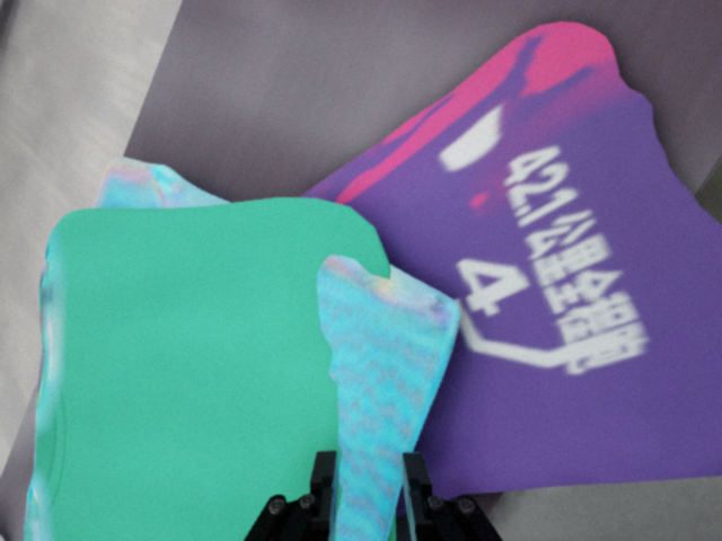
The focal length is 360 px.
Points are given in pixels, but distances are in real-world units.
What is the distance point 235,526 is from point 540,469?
0.157 meters

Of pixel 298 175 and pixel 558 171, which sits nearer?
pixel 558 171

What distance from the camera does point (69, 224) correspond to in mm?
305

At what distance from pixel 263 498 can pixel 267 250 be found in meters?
0.129

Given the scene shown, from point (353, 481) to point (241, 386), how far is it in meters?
0.078

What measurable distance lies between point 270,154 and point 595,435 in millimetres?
239

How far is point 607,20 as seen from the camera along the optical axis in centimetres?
16.0

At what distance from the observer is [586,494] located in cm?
43.0

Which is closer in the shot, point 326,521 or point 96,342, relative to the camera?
point 326,521

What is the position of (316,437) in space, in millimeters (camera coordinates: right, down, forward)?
(-22, 82, 175)

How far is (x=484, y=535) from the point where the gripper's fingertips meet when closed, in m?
0.053

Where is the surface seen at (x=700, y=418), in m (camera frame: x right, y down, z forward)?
(0.120, 0.052, 0.127)

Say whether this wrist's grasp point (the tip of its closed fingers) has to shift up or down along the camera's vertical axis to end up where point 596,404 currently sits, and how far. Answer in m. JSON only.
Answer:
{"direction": "up", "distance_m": 0.029}

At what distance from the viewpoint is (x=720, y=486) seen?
376mm

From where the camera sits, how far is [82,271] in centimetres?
28.8

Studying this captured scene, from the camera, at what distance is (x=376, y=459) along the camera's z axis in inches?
6.36

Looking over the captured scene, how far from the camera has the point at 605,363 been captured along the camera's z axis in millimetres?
141

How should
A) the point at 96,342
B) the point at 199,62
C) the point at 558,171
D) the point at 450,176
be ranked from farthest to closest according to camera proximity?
the point at 199,62 → the point at 96,342 → the point at 450,176 → the point at 558,171

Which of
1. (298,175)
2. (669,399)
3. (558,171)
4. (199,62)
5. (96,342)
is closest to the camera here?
(669,399)

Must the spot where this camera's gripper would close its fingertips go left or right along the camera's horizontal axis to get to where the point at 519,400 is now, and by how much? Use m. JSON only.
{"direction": "right", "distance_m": 0.064}

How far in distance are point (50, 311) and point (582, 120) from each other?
409 mm

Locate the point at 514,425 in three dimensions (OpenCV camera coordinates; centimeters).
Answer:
(6.6, 6.6, 15.4)

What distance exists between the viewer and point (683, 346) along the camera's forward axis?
0.131m

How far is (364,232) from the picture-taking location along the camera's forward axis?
17.7cm

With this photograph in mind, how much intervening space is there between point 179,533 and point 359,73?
295 millimetres

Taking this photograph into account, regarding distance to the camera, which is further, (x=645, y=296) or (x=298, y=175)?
(x=298, y=175)

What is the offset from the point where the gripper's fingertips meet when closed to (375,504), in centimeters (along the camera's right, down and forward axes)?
(0.2, 2.3, 1.1)
